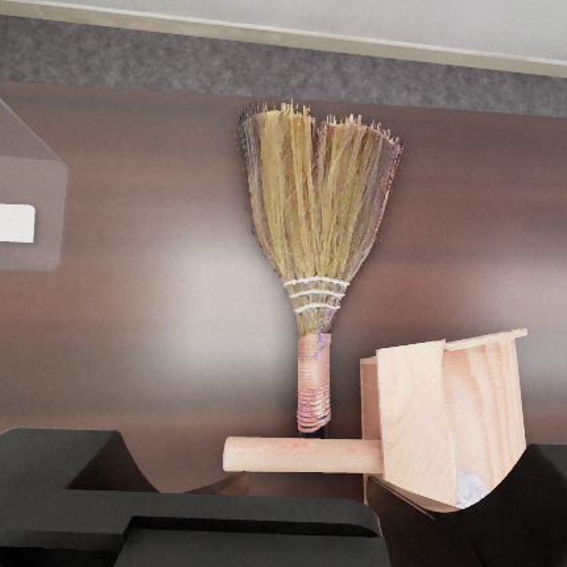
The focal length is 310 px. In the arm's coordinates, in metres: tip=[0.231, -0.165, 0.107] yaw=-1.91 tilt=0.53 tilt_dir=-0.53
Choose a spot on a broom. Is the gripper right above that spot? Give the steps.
Broom: pixel (334, 212)
Where the gripper would land: (290, 420)
Offset right in the image: about 0.033 m
Offset up in the image: about 0.188 m
Image right, in the arm's axes = (cos(yaw), sin(yaw)) = (cos(-1.91), sin(-1.91)) = (-0.333, -0.943)
Image up, in the arm's axes = (-sin(yaw), cos(yaw)) = (0.943, -0.333)
Move = offset right * image right + offset up * image up = 0.033 * (-0.333, -0.943) + 0.188 * (0.943, -0.333) = (0.166, -0.094) m
Target = tip + move = (0.231, -0.165) + (0.166, -0.094) = (0.397, -0.259) m
Distance to move = sqrt(0.166^2 + (-0.094)^2) = 0.191 m
Lined up (within 0.02 m)? 0.191 >= 0.02, so no
